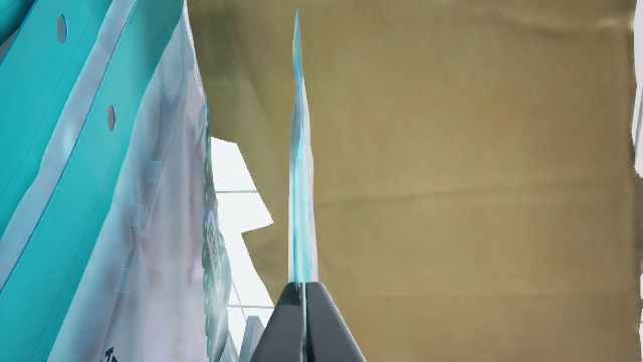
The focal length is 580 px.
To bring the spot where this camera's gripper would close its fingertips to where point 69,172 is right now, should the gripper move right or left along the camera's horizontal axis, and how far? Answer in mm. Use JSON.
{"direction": "left", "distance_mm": 57}

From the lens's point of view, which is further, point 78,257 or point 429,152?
point 429,152

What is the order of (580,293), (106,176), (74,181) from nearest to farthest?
(74,181), (106,176), (580,293)

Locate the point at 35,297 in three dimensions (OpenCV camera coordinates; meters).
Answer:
(-0.063, 0.025, 0.128)

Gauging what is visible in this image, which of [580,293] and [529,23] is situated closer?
[529,23]

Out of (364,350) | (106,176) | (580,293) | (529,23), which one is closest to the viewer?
(106,176)

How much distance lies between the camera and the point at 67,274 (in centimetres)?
14.3

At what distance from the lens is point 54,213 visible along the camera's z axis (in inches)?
5.24

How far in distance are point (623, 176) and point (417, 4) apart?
0.455 ft

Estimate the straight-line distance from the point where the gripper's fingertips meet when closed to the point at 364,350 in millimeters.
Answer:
349

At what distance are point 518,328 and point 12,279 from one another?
339mm

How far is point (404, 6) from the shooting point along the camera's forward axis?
283 mm

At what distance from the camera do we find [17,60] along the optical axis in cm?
13.2

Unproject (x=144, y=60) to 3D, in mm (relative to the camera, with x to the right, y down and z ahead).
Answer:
(-61, -41, 200)

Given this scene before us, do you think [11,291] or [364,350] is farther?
[364,350]

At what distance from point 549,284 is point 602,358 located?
0.236ft

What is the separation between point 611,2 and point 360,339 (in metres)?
0.286

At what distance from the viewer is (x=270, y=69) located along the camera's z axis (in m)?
0.325

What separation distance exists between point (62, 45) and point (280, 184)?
0.731 feet

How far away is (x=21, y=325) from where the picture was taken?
123 mm

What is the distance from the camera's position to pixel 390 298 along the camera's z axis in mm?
404

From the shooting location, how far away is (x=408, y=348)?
42.9cm

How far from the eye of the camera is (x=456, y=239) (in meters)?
0.357

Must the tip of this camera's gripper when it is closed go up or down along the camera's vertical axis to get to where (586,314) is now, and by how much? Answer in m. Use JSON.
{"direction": "down", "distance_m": 0.058}

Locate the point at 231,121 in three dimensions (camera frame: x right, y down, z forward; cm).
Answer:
(-5.4, -3.6, 35.4)

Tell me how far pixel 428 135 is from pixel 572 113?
0.239ft

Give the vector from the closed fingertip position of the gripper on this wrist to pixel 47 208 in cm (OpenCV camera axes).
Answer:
(-5.7, -1.8, 1.5)
